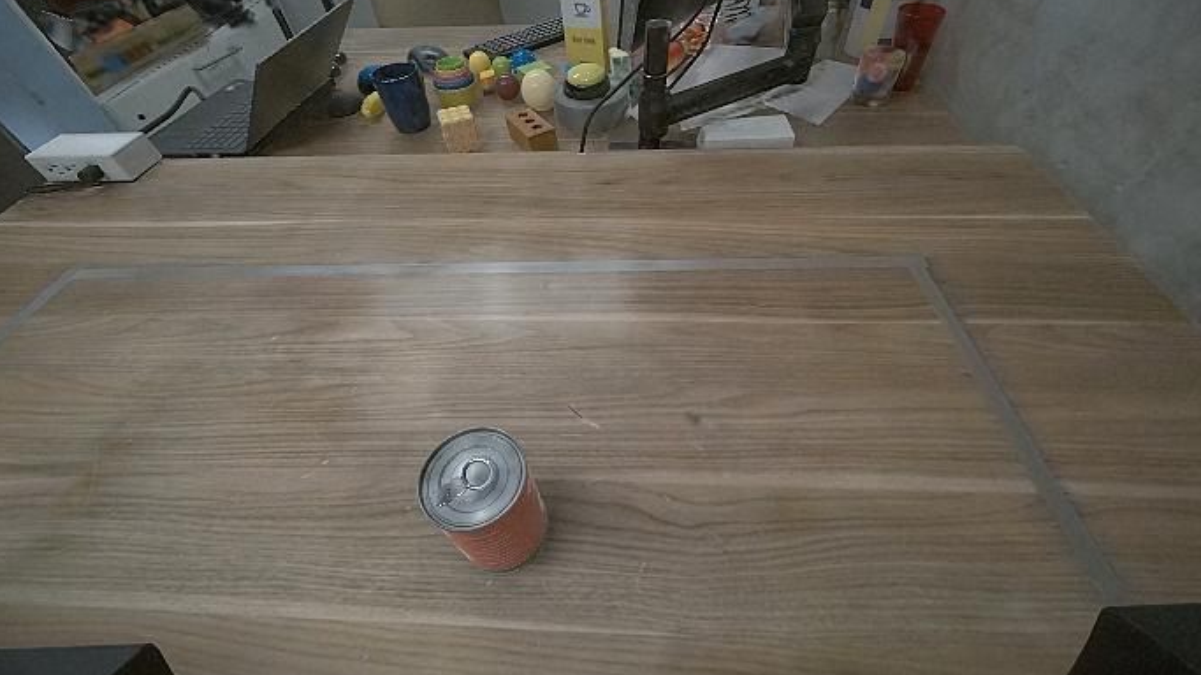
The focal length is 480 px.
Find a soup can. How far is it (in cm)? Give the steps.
Position in the image: (512, 519)
Edge pixels: (449, 537), (527, 463)
Span in pixels = √((527 − 449)² + (537 − 463)²) = 108 px
Actual span ≈ 6.2 cm
Distance from the camera = focal length × actual span / span in pixels = 480 × 6.2 / 108 = 27.6 cm
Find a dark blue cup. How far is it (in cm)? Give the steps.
Position in the image: (396, 97)
Edge pixels: (391, 63), (420, 131)
Span in pixels = √((420 − 391)² + (131 − 63)²) = 74 px
Actual span ≈ 13.1 cm
Distance from the camera = focal length × actual span / span in pixels = 480 × 13.1 / 74 = 85.0 cm
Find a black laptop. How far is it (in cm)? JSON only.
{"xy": [278, 83], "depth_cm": 83.0}
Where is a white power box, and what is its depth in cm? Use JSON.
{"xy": [132, 160], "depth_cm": 73.2}
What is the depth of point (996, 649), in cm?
31.0
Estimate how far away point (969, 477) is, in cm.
38.3
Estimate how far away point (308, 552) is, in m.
0.369
